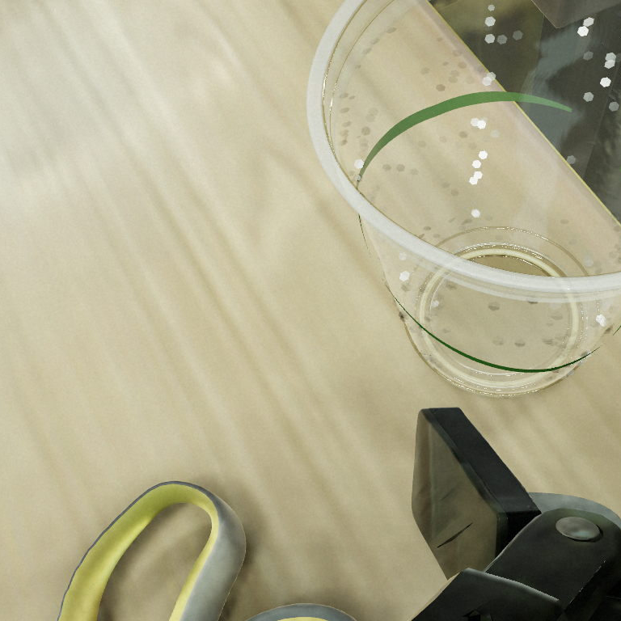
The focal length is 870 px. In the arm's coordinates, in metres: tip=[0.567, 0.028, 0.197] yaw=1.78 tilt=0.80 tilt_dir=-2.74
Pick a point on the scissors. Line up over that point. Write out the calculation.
Scissors: at (194, 603)
Spot straight below the gripper: (266, 535)
Error right in the picture ≈ -0.018 m
Error up in the picture ≈ -0.021 m
Picture right, in the arm's axes = (cos(yaw), sin(yaw)) = (cos(1.78), sin(1.78)) = (-0.208, 0.978)
Picture up, in the arm's axes = (-sin(yaw), cos(yaw)) = (-0.978, -0.208)
Move = error right * picture right + error up * picture up = -0.018 * (-0.208, 0.978) + (-0.021) * (-0.978, -0.208) = (0.024, -0.013) m
New position = tip + move = (0.567, 0.028) + (0.024, -0.013) = (0.591, 0.015) m
Distance to move = sqrt(0.024^2 + (-0.013)^2) = 0.027 m
Lined up to begin with (within 0.02 m)? 0.027 >= 0.02, so no
